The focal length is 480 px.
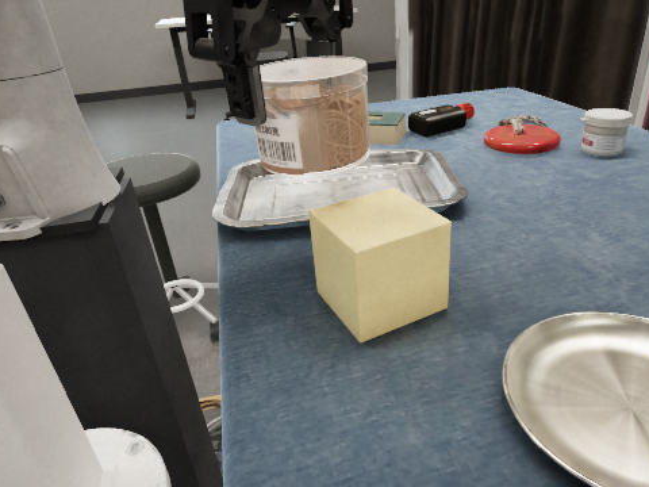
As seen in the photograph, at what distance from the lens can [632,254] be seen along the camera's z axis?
368mm

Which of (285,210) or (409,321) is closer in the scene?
(409,321)

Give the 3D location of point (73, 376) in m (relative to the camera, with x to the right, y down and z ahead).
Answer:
(-0.302, 0.161, 0.605)

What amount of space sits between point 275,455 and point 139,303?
397 mm

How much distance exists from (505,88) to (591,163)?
43.5 centimetres

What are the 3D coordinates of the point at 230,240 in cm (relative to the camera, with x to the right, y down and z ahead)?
(-8.7, -0.3, 45.7)

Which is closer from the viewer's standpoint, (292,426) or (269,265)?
(292,426)

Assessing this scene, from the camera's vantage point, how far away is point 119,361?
1.992ft

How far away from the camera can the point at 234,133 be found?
2.590 feet

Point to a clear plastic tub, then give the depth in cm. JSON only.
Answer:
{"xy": [337, 145], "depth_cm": 31.7}

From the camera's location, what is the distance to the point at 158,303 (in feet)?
2.23

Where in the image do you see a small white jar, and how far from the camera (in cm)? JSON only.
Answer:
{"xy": [599, 141], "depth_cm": 55.3}

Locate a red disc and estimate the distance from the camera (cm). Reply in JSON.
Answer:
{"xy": [513, 140], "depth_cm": 59.9}

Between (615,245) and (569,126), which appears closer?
(615,245)

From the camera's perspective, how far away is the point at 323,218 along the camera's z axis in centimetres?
32.1

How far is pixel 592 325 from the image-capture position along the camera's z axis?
0.951ft

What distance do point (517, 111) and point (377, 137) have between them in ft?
0.88

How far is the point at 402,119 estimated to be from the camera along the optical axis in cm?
68.7

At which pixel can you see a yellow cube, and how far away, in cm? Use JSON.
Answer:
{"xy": [363, 261], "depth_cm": 28.3}

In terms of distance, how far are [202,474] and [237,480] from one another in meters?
0.60

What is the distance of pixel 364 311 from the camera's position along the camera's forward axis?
300mm
